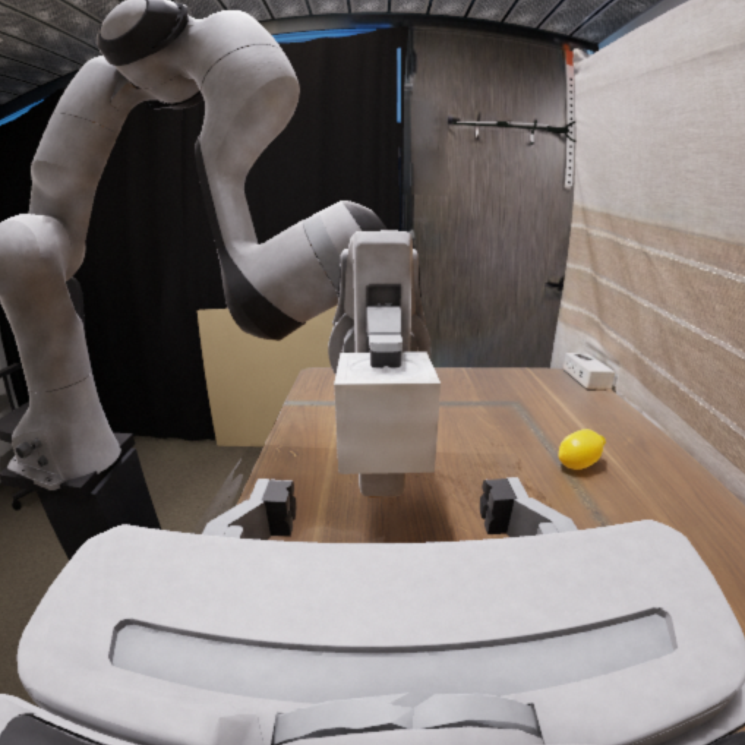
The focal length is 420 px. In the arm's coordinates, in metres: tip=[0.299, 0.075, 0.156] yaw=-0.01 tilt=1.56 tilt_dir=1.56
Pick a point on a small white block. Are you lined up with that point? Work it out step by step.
Small white block: pixel (406, 406)
Where the gripper would land if lowered vertically: (382, 712)
Error right in the image ≈ 0.009 m
Error up in the image ≈ 0.050 m
Image right, in the arm's axes = (cos(yaw), sin(yaw)) = (cos(-0.01), sin(-0.01)) = (1.000, -0.010)
Image up, in the arm's axes = (-sin(yaw), cos(yaw)) = (0.010, 1.000)
Move = error right × image right + error up × image up = 0.009 × (1.000, -0.010) + 0.050 × (0.010, 1.000) = (0.009, 0.050) m
New position = tip + move = (0.299, 0.075) + (0.009, 0.050) = (0.308, 0.125) m
Distance to move = √(0.009² + 0.050²) = 0.051 m
Lined up (within 0.02 m)? 0.051 ≥ 0.02, so no
